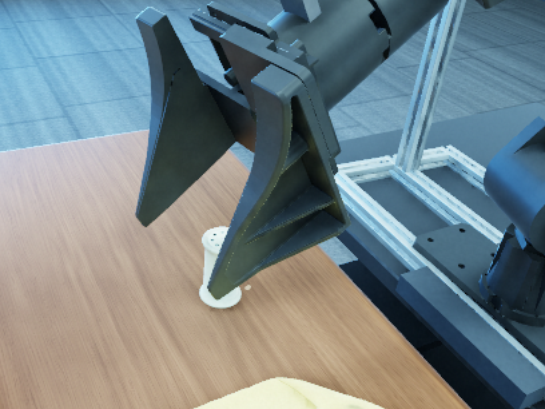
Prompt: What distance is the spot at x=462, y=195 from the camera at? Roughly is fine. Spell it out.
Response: seventy centimetres

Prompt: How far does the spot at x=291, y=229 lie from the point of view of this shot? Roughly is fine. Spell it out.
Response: thirty-one centimetres

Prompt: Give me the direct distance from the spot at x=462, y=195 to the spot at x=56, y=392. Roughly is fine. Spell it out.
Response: fifty-one centimetres

